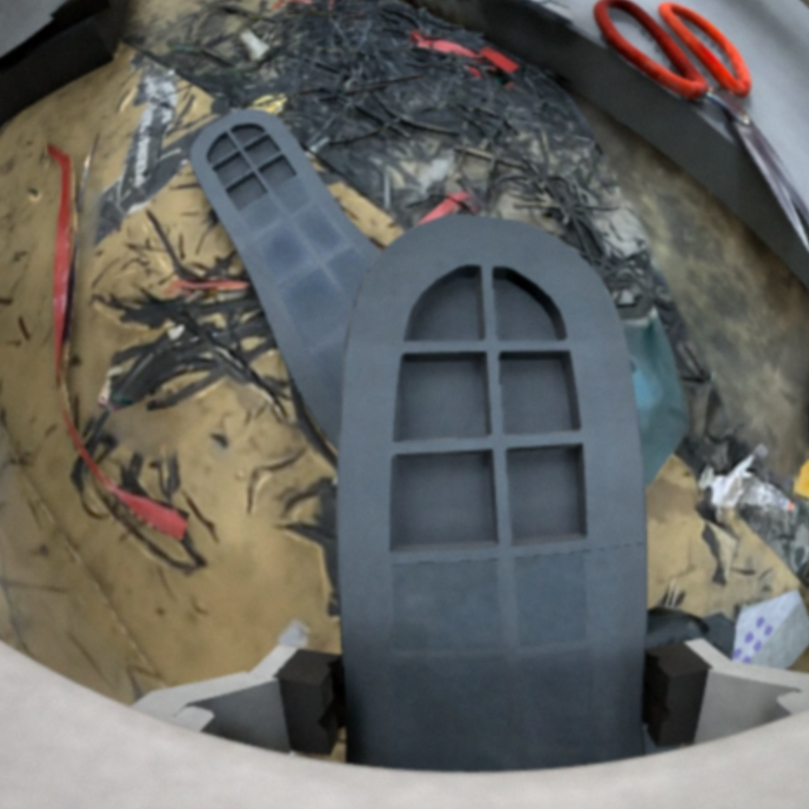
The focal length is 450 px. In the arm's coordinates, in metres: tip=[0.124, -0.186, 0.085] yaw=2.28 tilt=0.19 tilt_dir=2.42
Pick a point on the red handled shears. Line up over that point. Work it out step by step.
Red handled shears: at (769, 162)
Going straight down, the gripper lands at: (429, 556)
Error right in the picture ≈ 0.211 m
Error up in the picture ≈ 0.237 m
Picture right, in the arm's axes = (cos(yaw), sin(yaw)) = (cos(2.28), sin(2.28)) = (-0.651, 0.759)
Picture up, in the arm's axes = (-sin(yaw), cos(yaw)) = (-0.759, -0.651)
Move = error right × picture right + error up × picture up = 0.211 × (-0.651, 0.759) + 0.237 × (-0.759, -0.651) = (-0.317, 0.006) m
Target = tip + move = (0.124, -0.186) + (-0.317, 0.006) = (-0.193, -0.180) m
Length of the move = √((-0.317)² + 0.006²) = 0.317 m
Lined up already (within 0.02 m)? 0.317 ≥ 0.02, so no
